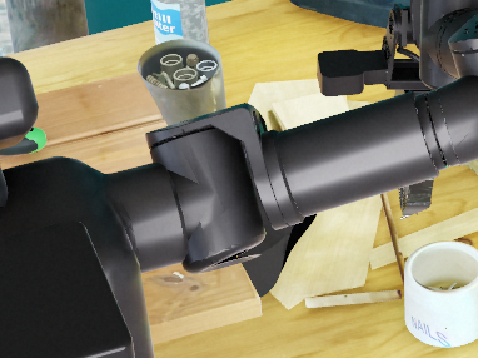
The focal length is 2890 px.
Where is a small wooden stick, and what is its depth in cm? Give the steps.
Pixel: (397, 297)
Endpoints: (305, 303), (401, 294)
Span in pixels = √((401 − 305)² + (303 − 294)²) = 96 px
Physical span ≈ 11.3 cm
Depth = focal length × physical span / span in pixels = 2890 × 11.3 / 96 = 340.2 cm
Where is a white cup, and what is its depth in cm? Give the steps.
Pixel: (423, 319)
Endpoints: (444, 240), (449, 346)
Span in pixels = √((449 − 444)² + (346 − 240)²) = 106 px
Physical span ≈ 12.4 cm
Depth = focal length × physical span / span in pixels = 2890 × 12.4 / 106 = 338.1 cm
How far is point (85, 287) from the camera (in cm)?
246.5
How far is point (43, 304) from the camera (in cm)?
245.2
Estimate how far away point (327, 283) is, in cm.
343.2
